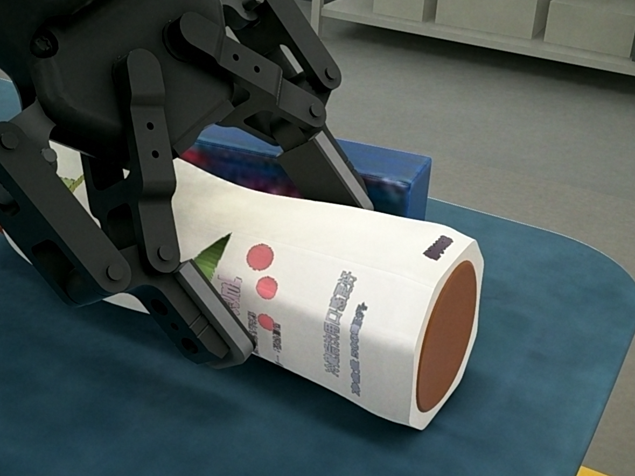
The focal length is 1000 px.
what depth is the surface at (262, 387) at The surface at (262, 387) has a depth from the camera of 35.1 cm.
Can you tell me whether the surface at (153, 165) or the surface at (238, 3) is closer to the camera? In the comparison between the surface at (153, 165) and the surface at (238, 3), the closer to the camera is the surface at (153, 165).
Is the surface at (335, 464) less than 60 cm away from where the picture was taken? Yep.
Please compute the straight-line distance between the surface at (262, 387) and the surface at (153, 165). The estimated distance from the surface at (153, 165) to the surface at (262, 387) is 9.4 cm.
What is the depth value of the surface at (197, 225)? From the lens, the surface at (197, 225) is about 34.5 cm away.
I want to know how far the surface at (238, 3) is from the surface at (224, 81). Measured point to point, the surface at (238, 3) and the surface at (224, 81) are 3.8 cm apart.
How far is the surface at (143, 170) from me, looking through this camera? The surface at (143, 170) appears at a camera distance of 30.1 cm.
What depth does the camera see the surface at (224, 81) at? The surface at (224, 81) appears at a camera distance of 33.8 cm.
